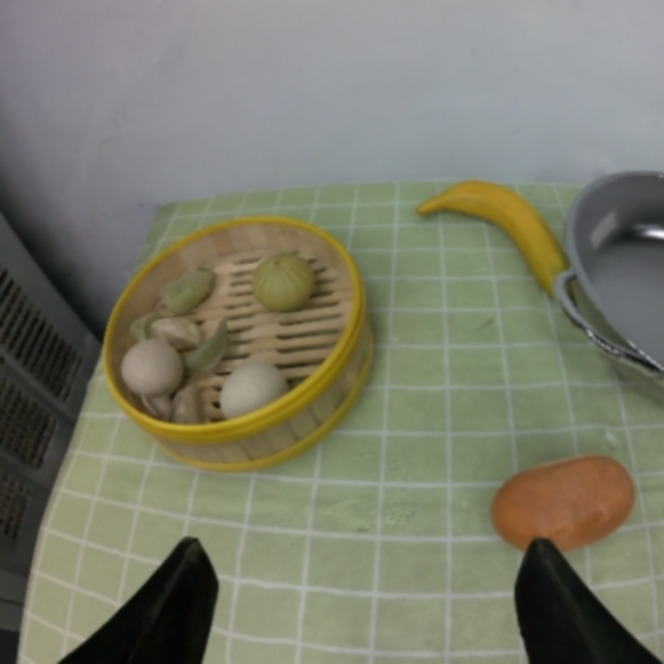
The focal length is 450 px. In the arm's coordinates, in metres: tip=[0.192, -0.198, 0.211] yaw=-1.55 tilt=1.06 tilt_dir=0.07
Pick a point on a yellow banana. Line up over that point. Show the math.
Yellow banana: pixel (468, 192)
Spot straight below the gripper: (401, 600)
Gap right in the picture ≈ 0.077 m
Gap up in the picture ≈ 0.370 m
Picture right, in the arm's axes = (cos(yaw), sin(yaw)) = (cos(-1.55), sin(-1.55)) = (0.021, -1.000)
Picture up, in the arm's axes = (-sin(yaw), cos(yaw)) = (1.000, 0.021)
Move = gap right × picture right + gap up × picture up = 0.077 × (0.021, -1.000) + 0.370 × (1.000, 0.021) = (0.372, -0.069) m
Target = tip + move = (0.192, -0.198) + (0.372, -0.069) = (0.564, -0.267) m
Length of the move = √(0.372² + (-0.069)²) = 0.378 m
Lined up before the move (within 0.02 m)? 0.378 ≥ 0.02, so no
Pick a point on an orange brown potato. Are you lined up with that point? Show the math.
Orange brown potato: pixel (538, 506)
Spot straight below the gripper: (401, 600)
Gap right in the picture ≈ 0.081 m
Gap up in the picture ≈ 0.046 m
Picture right, in the arm's axes = (cos(yaw), sin(yaw)) = (cos(-1.55), sin(-1.55)) = (0.021, -1.000)
Picture up, in the arm's axes = (-sin(yaw), cos(yaw)) = (1.000, 0.021)
Move = gap right × picture right + gap up × picture up = 0.081 × (0.021, -1.000) + 0.046 × (1.000, 0.021) = (0.048, -0.080) m
Target = tip + move = (0.192, -0.198) + (0.048, -0.080) = (0.240, -0.278) m
Length of the move = √(0.048² + (-0.080)²) = 0.093 m
Lined up (within 0.02 m)? 0.093 ≥ 0.02, so no
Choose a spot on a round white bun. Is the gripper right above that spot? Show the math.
Round white bun: pixel (145, 374)
Spot straight below the gripper: (401, 600)
Gap right in the picture ≈ -0.182 m
Gap up in the picture ≈ 0.139 m
Picture right, in the arm's axes = (cos(yaw), sin(yaw)) = (cos(-1.55), sin(-1.55)) = (0.021, -1.000)
Picture up, in the arm's axes = (-sin(yaw), cos(yaw)) = (1.000, 0.021)
Move = gap right × picture right + gap up × picture up = -0.182 × (0.021, -1.000) + 0.139 × (1.000, 0.021) = (0.135, 0.185) m
Target = tip + move = (0.192, -0.198) + (0.135, 0.185) = (0.327, -0.013) m
Length of the move = √(0.135² + 0.185²) = 0.229 m
Lined up (within 0.02 m)? 0.229 ≥ 0.02, so no
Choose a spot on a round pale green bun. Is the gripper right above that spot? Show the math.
Round pale green bun: pixel (275, 278)
Spot straight below the gripper: (401, 600)
Gap right in the picture ≈ -0.092 m
Gap up in the picture ≈ 0.225 m
Picture right, in the arm's axes = (cos(yaw), sin(yaw)) = (cos(-1.55), sin(-1.55)) = (0.021, -1.000)
Picture up, in the arm's axes = (-sin(yaw), cos(yaw)) = (1.000, 0.021)
Move = gap right × picture right + gap up × picture up = -0.092 × (0.021, -1.000) + 0.225 × (1.000, 0.021) = (0.223, 0.097) m
Target = tip + move = (0.192, -0.198) + (0.223, 0.097) = (0.415, -0.101) m
Length of the move = √(0.223² + 0.097²) = 0.243 m
Lined up (within 0.02 m)? 0.243 ≥ 0.02, so no
